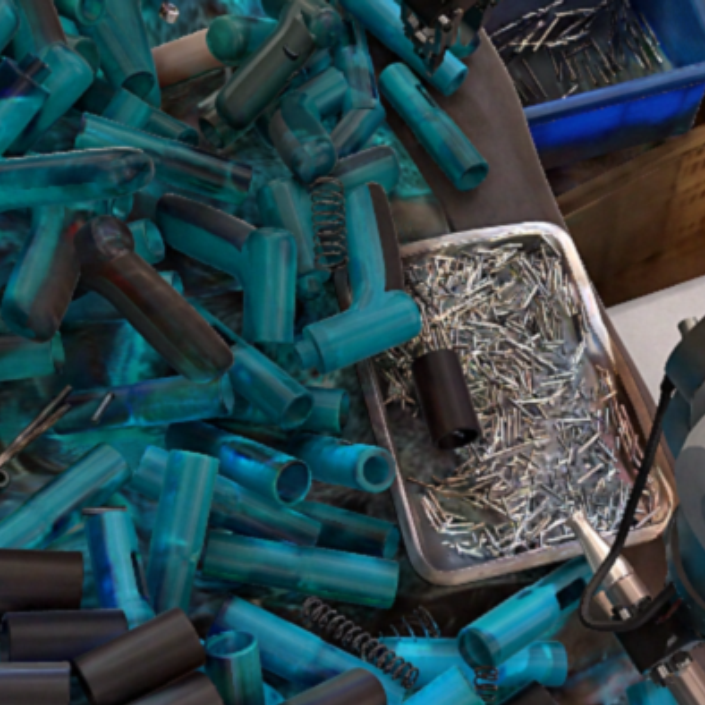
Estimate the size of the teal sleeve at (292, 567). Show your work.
Physical span ≈ 11.6 cm
Endpoints: (206, 553), (397, 585)
Span in the image = √((397 - 206)² + (585 - 553)²) = 194 px
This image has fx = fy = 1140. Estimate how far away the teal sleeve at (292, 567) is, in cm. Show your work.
Depth = focal length · physical span / span in the image = 1140 · 11.6 / 194 = 68.2 cm
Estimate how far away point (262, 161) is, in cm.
87.6
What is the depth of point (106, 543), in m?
0.638
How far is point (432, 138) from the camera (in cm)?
86.6
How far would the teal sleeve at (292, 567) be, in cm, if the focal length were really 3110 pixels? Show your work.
Depth = focal length · physical span / span in the image = 3110 · 11.6 / 194 = 186.0 cm
